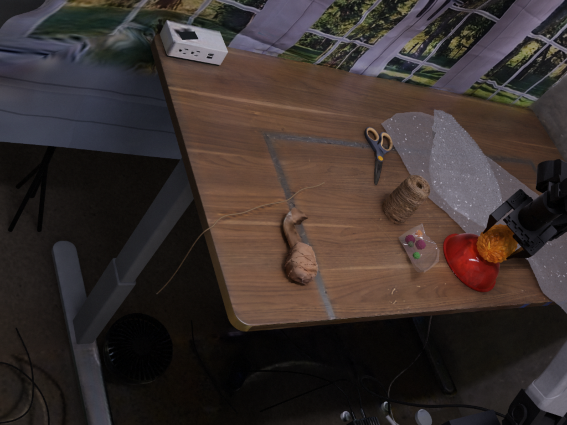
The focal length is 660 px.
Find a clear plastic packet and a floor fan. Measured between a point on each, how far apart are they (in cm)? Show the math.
Clear plastic packet: at (418, 241), depth ≈ 149.2 cm
Floor fan: at (150, 355), depth ≈ 195.5 cm
Gap across the image ≈ 78.5 cm
Depth gap = 195.5 − 149.2 = 46.3 cm
Distance = √(gap across the image² + depth gap²) = √(78.5² + 46.3²) = 91.1 cm
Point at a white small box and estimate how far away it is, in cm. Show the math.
Position in the image: (206, 50)
Edges: (160, 37), (227, 50)
Span in pixels = √((227 − 160)² + (50 − 37)²) = 68 px
Real span ≈ 15.3 cm
Depth = focal length × real span / span in pixels = 660 × 15.3 / 68 = 148.5 cm
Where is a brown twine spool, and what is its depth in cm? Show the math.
Position in the image: (407, 206)
Edges: (387, 217), (425, 180)
Span in pixels = √((425 − 387)² + (217 − 180)²) = 53 px
Real span ≈ 12.4 cm
Depth = focal length × real span / span in pixels = 660 × 12.4 / 53 = 154.4 cm
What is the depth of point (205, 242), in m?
2.38
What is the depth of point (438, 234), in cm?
162.4
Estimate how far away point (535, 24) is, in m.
1.93
